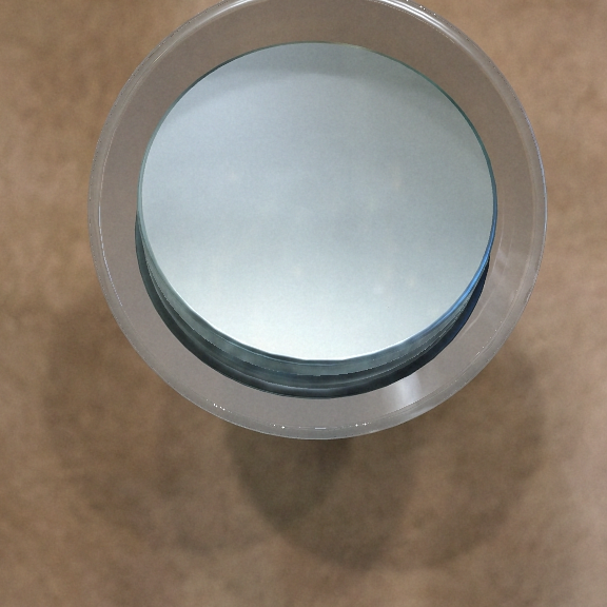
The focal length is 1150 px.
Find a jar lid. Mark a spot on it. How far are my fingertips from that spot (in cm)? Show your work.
Where the fingertips would meet: at (315, 506), depth: about 8.4 cm
Jar lid: at (375, 202), depth: about 13.2 cm
Forward = object depth - fingertip depth = 13.2 - 8.4 = 4.8 cm
Right of the fingertips: about 0.8 cm
Down from the fingertips: about -2.6 cm
Distance = sqrt(forward^2 + right^2 + down^2) = sqrt(4.8^2 + 0.8^2 + (-2.6)^2) = 5.5 cm
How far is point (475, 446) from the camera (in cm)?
19.7
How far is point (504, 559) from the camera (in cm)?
20.1
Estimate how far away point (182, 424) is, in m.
0.197
